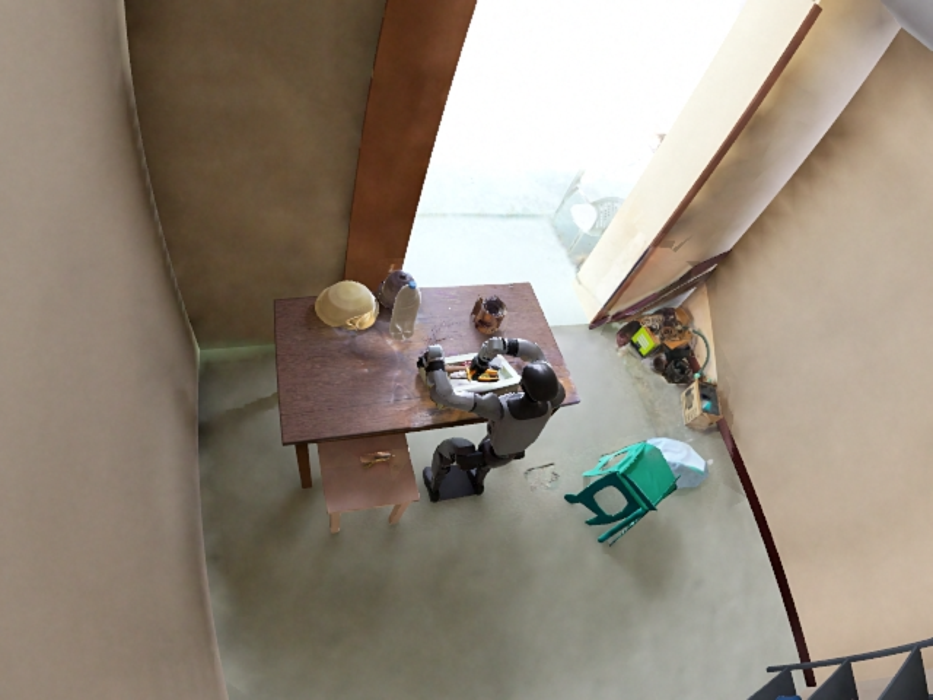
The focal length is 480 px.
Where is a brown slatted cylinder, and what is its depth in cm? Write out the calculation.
Pixel: (484, 317)
Edges: (479, 330), (496, 296)
Span in pixels = √((496 − 479)² + (330 − 296)²) = 38 px
Actual span ≈ 17.7 cm
Depth = focal length × actual span ÷ span in pixels = 480 × 17.7 ÷ 38 = 223.6 cm
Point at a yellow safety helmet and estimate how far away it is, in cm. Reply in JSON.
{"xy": [350, 305], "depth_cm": 190.8}
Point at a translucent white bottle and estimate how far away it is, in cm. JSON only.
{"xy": [404, 314], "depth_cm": 188.2}
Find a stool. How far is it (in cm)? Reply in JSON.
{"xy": [359, 484], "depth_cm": 187.2}
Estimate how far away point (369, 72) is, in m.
1.476
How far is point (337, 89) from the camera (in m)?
1.502
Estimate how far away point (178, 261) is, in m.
1.951
